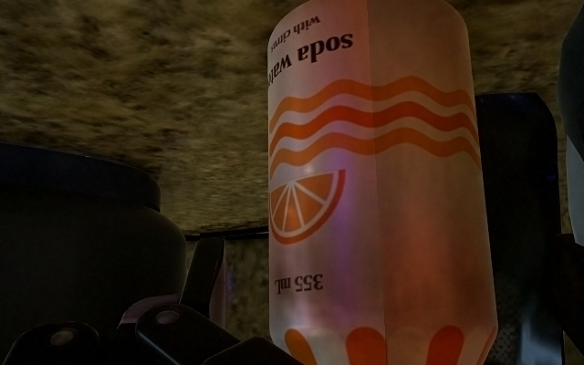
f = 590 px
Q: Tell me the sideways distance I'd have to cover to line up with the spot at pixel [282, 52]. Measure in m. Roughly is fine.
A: left 0.03 m
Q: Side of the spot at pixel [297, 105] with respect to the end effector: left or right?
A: left
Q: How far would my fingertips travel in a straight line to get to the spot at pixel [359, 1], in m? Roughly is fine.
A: 0.07 m
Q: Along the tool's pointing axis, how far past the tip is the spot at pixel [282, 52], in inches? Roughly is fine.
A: 1 in
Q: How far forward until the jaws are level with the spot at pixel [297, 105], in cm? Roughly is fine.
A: 1 cm
